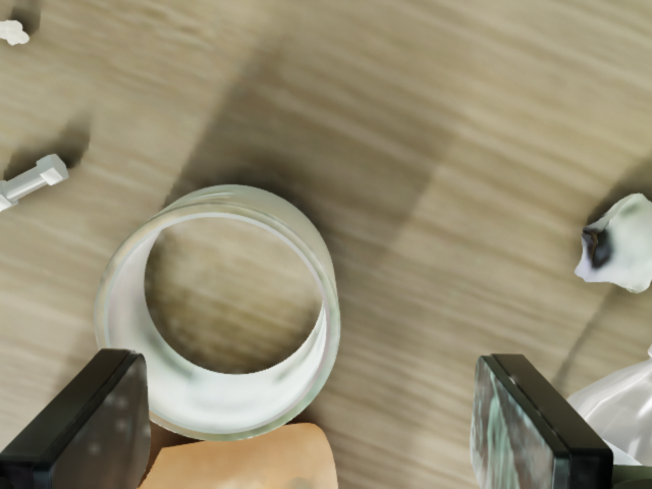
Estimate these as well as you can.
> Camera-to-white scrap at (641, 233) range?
Roughly 23.7 cm.
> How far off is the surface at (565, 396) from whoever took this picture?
Roughly 26.4 cm.
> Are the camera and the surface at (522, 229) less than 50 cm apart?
Yes.
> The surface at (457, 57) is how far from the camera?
Roughly 23.2 cm.
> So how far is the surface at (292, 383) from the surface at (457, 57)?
Roughly 13.9 cm.
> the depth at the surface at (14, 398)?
Roughly 25.9 cm.
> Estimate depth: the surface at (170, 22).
Roughly 22.7 cm.
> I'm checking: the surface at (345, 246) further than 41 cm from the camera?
No.
